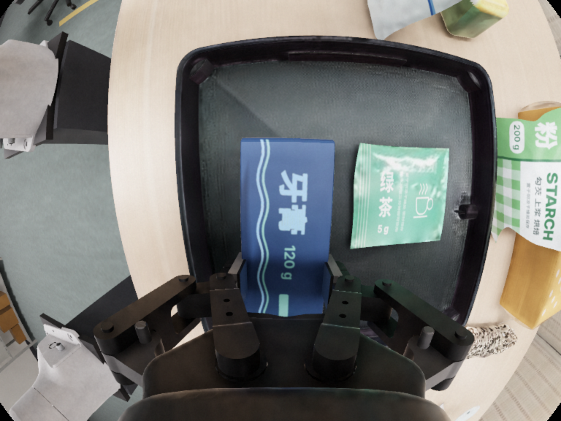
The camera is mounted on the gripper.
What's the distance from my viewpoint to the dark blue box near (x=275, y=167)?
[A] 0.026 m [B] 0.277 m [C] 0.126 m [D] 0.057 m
[C]
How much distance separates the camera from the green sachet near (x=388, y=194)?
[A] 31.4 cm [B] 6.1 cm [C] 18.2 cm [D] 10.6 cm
[C]
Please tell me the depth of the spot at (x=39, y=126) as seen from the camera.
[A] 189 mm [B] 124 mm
[A]
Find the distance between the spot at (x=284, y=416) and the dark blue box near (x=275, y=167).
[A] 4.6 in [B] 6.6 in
[A]
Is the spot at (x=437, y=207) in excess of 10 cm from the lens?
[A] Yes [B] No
[A]
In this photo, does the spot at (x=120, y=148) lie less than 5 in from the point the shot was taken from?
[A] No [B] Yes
[A]
